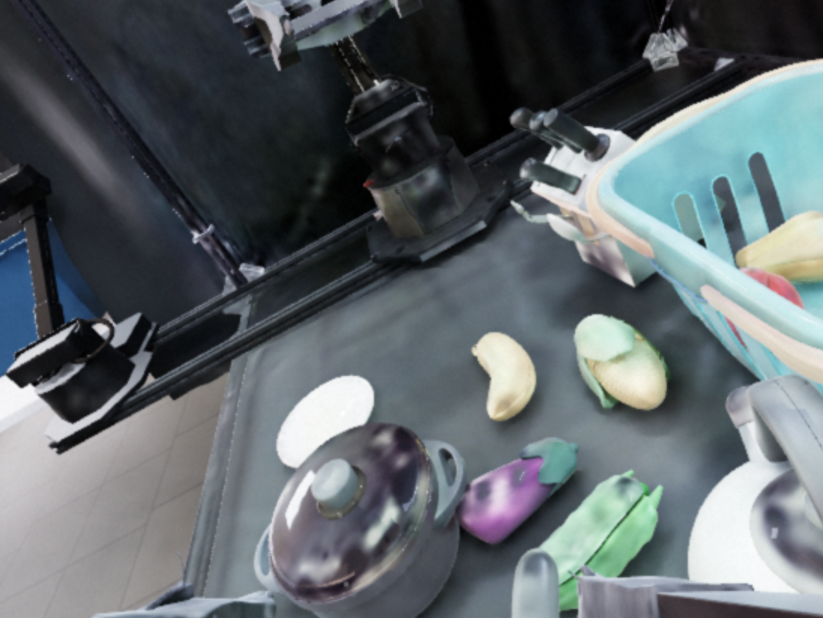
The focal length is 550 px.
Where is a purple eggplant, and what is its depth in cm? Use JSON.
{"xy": [491, 495], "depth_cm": 32.8}
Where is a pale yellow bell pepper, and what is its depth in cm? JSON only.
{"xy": [808, 260], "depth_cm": 35.8}
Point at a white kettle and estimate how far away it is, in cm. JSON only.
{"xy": [766, 415], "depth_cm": 19.8}
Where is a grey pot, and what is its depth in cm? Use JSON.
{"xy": [433, 560], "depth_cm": 31.5}
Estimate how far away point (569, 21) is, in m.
0.796
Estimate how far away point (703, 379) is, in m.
0.363
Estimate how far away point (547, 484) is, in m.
0.330
